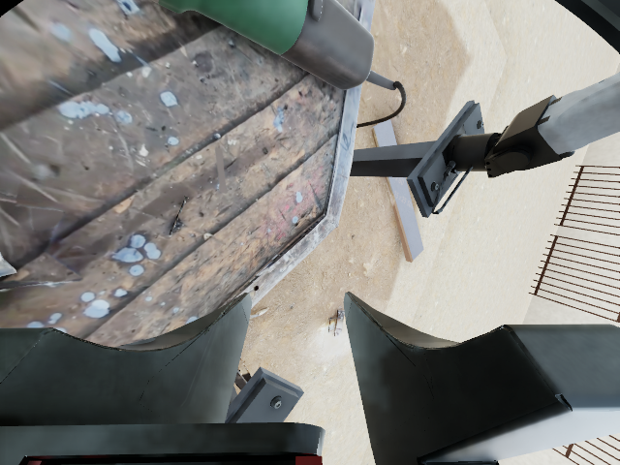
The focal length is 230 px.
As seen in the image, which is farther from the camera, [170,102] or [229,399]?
[170,102]

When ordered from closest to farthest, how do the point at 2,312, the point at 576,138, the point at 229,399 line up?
the point at 229,399 → the point at 2,312 → the point at 576,138

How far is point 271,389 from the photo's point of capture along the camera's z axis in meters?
0.31

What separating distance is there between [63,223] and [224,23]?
0.21m

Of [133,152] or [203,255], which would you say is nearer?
[133,152]

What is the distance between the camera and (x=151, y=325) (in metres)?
0.24

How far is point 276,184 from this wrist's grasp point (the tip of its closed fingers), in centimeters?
17.5

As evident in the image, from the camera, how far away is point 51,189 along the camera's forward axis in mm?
184

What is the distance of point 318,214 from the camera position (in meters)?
0.33

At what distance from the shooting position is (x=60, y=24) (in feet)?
0.56

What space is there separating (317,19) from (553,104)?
12.87 inches

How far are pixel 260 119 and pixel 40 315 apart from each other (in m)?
0.27

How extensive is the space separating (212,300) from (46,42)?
0.25 m

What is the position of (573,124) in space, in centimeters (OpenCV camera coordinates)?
(31.1, -12.8, 27.7)

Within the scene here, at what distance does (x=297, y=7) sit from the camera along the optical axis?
0.20 metres

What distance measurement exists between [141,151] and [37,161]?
0.07 m

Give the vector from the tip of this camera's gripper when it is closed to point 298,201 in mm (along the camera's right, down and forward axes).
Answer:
(-7, -75, 167)

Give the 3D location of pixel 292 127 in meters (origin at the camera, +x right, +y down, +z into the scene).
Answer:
(-0.022, -0.126, 0.281)

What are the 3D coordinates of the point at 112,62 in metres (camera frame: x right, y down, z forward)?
(-0.158, -0.137, 0.188)

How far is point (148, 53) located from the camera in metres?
0.20

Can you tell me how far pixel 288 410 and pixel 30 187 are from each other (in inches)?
14.78

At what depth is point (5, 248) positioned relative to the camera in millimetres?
177

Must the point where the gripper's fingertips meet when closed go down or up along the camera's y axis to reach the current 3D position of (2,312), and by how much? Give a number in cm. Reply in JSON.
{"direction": "down", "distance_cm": 2.8}

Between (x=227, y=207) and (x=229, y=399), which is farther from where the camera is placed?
(x=227, y=207)

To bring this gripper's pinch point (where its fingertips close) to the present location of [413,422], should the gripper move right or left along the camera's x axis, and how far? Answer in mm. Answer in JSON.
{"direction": "right", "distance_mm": 35}

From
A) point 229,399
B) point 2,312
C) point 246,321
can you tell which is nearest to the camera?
point 229,399

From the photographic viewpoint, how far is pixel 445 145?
0.42 metres
